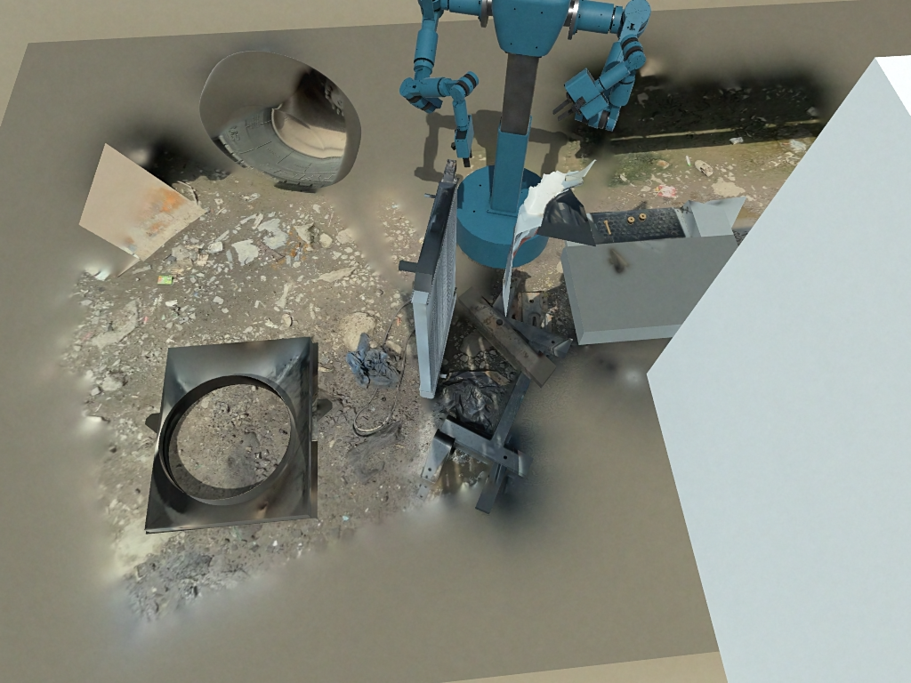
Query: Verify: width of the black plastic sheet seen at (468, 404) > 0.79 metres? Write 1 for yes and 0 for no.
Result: 0
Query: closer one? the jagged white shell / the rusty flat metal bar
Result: The jagged white shell.
